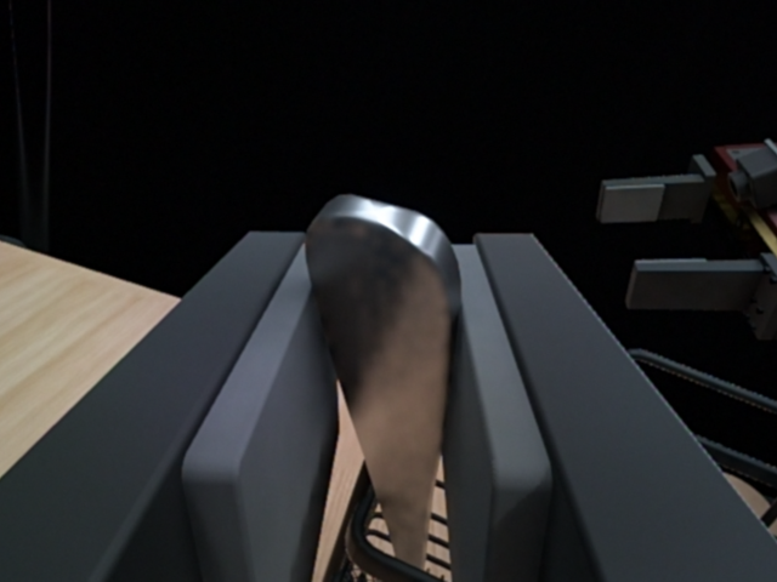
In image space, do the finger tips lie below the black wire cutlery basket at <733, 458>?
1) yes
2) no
2
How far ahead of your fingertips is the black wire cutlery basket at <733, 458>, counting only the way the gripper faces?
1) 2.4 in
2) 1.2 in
1
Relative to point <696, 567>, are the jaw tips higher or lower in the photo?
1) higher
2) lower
1
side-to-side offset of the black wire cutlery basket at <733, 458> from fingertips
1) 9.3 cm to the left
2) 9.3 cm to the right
2
